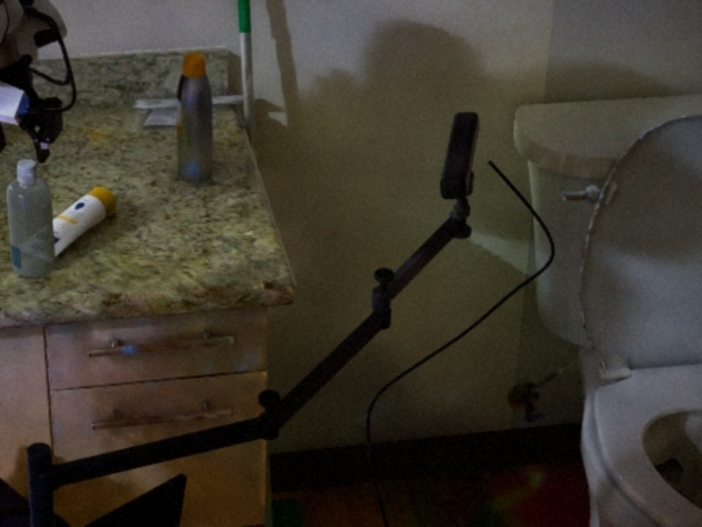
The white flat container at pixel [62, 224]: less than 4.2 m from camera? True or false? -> true
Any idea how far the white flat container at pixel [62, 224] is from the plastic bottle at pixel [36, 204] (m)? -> roughly 0.14 m
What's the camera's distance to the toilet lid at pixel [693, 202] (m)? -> Its depth is about 2.94 m.
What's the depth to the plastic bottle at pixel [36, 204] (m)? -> Estimated at 2.41 m.
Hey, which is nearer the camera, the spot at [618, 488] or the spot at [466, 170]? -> The spot at [466, 170] is nearer the lens.
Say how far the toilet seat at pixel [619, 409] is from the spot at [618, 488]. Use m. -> roughly 0.18 m
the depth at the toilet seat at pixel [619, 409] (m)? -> About 2.96 m from the camera.
